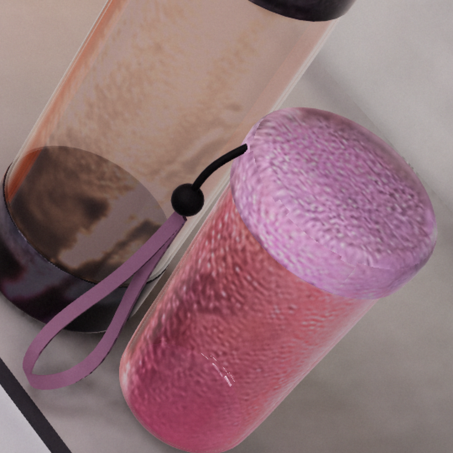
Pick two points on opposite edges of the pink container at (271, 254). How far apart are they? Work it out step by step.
Actual size ≈ 14.1 cm
Opposite edges: (123, 396), (387, 144)
Size in the image = √((387 − 123)² + (396 − 144)²) = 365 px
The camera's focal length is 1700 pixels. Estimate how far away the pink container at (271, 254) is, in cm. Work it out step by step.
Distance = focal length × actual size / size in the image = 1700 × 14.1 / 365 = 65.7 cm
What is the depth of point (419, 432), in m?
0.74
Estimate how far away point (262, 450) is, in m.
0.69
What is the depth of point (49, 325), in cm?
64.4
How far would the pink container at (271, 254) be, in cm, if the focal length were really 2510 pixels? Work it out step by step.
Distance = focal length × actual size / size in the image = 2510 × 14.1 / 365 = 97.0 cm
